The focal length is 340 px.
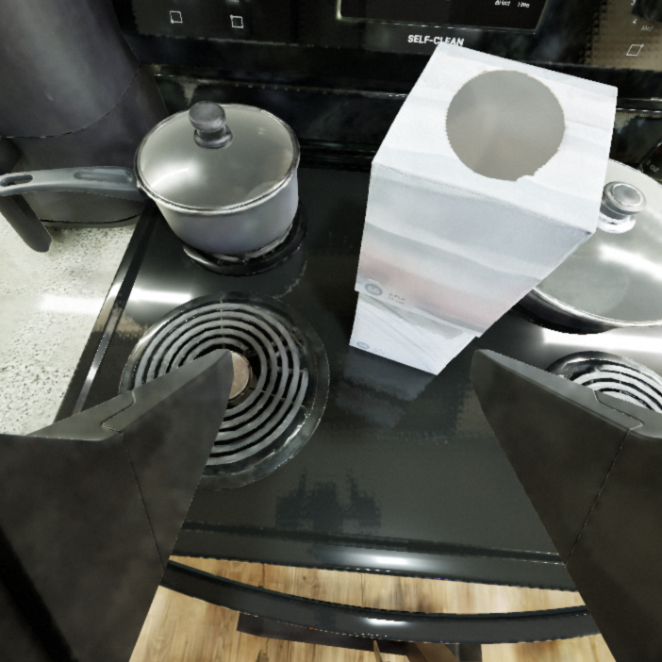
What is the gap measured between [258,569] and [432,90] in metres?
1.261

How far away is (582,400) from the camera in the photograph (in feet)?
0.231

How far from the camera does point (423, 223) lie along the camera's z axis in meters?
0.192

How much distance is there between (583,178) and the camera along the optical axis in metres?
0.169

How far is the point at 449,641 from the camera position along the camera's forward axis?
0.341 m

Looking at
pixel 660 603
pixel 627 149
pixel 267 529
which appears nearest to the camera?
pixel 660 603

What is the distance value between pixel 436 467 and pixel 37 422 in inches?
18.57

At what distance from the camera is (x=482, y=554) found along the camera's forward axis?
31.5 cm

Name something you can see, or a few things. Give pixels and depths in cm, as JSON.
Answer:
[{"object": "grey saucepan", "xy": [197, 234], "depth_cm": 40.8}, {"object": "tissue box", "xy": [459, 260], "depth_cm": 20.6}, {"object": "oven door handle", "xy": [340, 622], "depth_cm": 34.5}]

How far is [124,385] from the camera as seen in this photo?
37.8cm

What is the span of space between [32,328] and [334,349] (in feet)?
1.373

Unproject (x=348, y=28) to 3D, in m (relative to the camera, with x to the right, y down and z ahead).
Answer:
(0.021, -0.357, 0.402)

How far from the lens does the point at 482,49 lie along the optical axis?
408 millimetres

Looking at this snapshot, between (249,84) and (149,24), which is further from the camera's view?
(249,84)

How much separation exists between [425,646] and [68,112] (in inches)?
47.33

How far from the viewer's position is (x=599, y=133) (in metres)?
0.183

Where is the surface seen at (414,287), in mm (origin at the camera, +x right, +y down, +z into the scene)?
(62, -32, 249)

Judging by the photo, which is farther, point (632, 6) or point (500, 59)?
point (632, 6)
